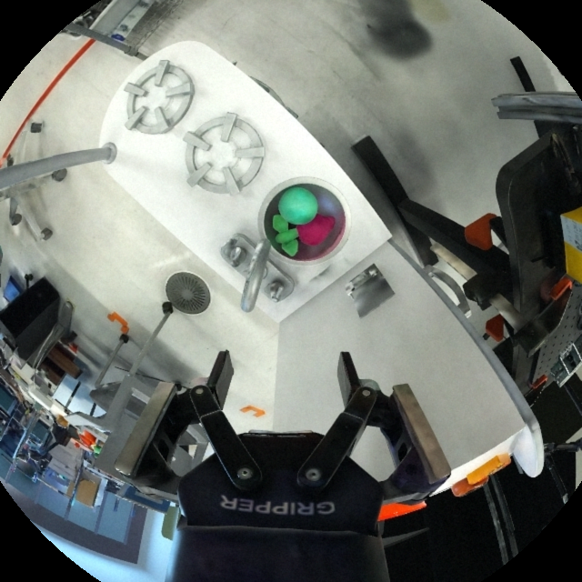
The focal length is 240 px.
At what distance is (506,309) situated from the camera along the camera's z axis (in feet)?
0.648

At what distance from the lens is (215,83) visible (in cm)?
26.8

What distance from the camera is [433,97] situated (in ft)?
1.845

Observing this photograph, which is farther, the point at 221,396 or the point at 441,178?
the point at 441,178

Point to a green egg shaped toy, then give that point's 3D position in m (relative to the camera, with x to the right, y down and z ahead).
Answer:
(296, 212), at (0.009, -0.124, 0.365)

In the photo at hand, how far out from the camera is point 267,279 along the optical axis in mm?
446

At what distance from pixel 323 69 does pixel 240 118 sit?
1.808 ft

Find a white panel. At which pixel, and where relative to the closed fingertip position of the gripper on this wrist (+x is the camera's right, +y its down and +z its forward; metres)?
(500, 372), offset (0.190, 0.025, -0.025)

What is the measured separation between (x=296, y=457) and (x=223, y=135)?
390 millimetres

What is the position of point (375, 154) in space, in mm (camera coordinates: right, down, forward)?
(279, -454, 672)

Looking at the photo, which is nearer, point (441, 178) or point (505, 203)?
point (505, 203)

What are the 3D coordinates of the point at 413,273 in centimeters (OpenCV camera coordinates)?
(17.8, -2.6, 31.7)

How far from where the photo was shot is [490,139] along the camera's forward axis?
23.96 inches

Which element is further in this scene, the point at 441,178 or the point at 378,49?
the point at 441,178

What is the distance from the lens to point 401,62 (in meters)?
0.501

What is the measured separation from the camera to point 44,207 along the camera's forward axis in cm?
72.4

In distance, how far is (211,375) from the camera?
132 mm

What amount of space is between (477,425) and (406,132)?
0.888 m

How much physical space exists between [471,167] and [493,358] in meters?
0.952
